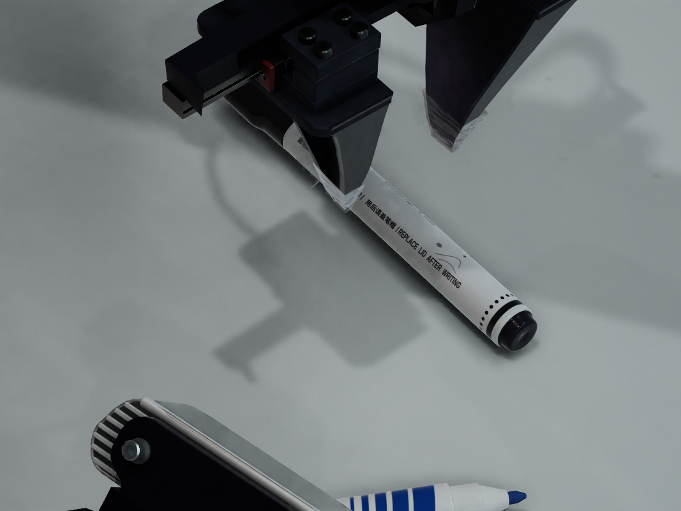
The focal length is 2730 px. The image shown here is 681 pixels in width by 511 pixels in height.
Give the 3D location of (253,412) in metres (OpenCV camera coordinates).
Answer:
(-0.027, 0.049, 0.846)

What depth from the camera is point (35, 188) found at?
2.966ft

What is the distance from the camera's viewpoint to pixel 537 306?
877 mm

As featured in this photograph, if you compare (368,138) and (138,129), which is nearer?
(368,138)

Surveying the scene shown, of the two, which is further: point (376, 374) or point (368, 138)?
point (376, 374)

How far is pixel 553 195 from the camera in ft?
2.981

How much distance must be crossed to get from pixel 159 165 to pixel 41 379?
97 mm

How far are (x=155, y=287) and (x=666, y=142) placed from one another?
0.183 m

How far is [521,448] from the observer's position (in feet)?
2.756

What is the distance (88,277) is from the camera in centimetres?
88.0

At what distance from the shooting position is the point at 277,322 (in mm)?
870

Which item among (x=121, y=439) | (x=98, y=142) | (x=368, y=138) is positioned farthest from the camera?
(x=98, y=142)

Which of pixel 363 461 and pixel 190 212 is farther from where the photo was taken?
pixel 190 212

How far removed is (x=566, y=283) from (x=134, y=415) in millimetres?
249

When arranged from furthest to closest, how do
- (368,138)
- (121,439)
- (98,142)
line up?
(98,142)
(368,138)
(121,439)

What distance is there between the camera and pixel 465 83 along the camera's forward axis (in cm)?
84.7

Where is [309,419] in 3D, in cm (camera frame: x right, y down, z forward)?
(-0.9, 5.1, 84.5)

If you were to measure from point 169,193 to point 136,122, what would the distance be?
3.4cm

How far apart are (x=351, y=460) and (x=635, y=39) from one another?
0.210m

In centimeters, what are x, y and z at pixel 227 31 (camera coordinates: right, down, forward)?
(-3.2, -6.3, 76.8)

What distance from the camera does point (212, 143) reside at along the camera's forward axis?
91.9 centimetres

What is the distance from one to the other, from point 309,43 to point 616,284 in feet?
0.548

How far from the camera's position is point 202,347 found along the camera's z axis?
2.829 ft
